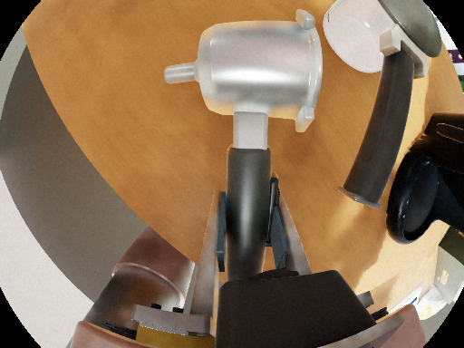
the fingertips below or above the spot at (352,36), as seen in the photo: below
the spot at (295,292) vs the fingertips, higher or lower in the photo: lower
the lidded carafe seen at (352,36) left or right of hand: right
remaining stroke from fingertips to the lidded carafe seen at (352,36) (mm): 49
